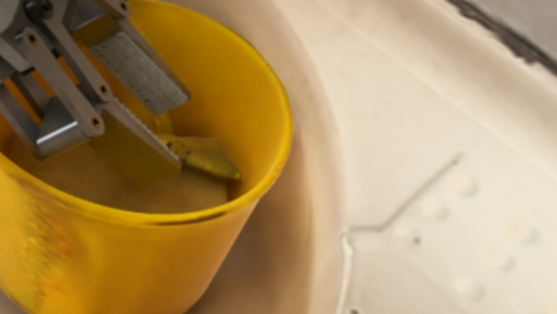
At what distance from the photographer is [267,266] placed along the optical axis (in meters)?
0.53

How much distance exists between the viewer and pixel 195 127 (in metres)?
0.54

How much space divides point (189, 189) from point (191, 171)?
0.02 metres

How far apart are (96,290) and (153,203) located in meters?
0.06

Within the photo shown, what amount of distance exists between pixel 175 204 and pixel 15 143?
9.2 cm

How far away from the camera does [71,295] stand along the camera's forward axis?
0.45 metres

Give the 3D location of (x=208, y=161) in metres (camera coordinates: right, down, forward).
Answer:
(-0.038, 0.002, 0.497)

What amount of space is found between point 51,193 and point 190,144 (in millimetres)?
128

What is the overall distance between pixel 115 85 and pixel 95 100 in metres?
0.13

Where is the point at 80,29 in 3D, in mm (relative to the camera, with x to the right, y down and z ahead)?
(-96, -62, 450)

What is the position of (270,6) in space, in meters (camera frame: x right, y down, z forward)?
(-0.004, -0.078, 0.480)

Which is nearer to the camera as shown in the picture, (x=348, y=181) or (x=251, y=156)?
(x=348, y=181)

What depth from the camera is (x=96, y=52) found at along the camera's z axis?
0.46 metres

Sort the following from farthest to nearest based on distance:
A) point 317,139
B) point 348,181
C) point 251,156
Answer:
point 251,156 → point 317,139 → point 348,181

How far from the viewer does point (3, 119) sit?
1.623 ft

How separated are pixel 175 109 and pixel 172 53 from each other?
3.6 centimetres

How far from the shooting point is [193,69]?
0.52m

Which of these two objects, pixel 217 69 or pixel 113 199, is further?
pixel 217 69

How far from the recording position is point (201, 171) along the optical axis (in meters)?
0.51

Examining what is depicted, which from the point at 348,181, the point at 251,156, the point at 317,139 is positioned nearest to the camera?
the point at 348,181

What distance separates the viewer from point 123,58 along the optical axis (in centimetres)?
46.1

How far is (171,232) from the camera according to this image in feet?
1.34

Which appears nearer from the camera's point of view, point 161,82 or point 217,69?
point 161,82
